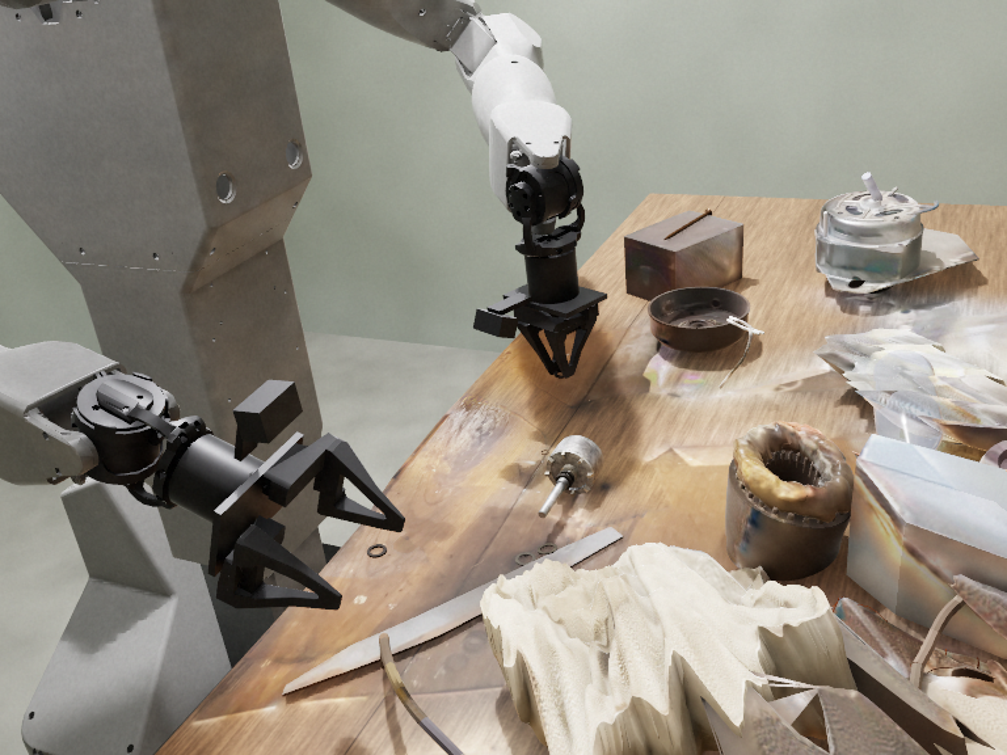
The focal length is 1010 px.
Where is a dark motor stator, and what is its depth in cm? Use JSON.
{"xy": [800, 502], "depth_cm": 85.4}
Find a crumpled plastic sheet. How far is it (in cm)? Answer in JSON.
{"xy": [963, 413], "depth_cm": 103.3}
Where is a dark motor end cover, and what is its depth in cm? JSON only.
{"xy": [690, 330], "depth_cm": 125.8}
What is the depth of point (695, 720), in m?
0.70
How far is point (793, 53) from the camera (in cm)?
235.1
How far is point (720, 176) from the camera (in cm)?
255.9
